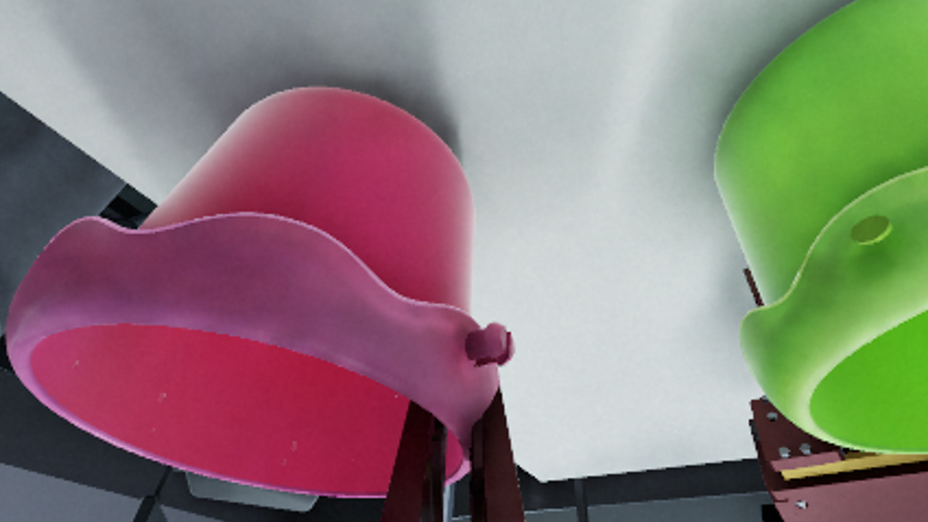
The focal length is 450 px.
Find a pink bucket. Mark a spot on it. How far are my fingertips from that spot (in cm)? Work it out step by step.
Where the fingertips would meet: pixel (458, 376), depth ≈ 13.5 cm
Pink bucket: pixel (324, 348), depth ≈ 7.9 cm
Forward = object depth - fingertip depth = 7.9 - 13.5 = -5.6 cm
Right of the fingertips ≈ -2.2 cm
Down from the fingertips ≈ -1.5 cm
Straight-line distance = √(forward² + right² + down²) = √((-5.6)² + (-2.2)² + (-1.5)²) = 6.2 cm
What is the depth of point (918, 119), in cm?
9.8
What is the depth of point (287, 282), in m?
0.078
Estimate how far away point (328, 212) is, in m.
0.102
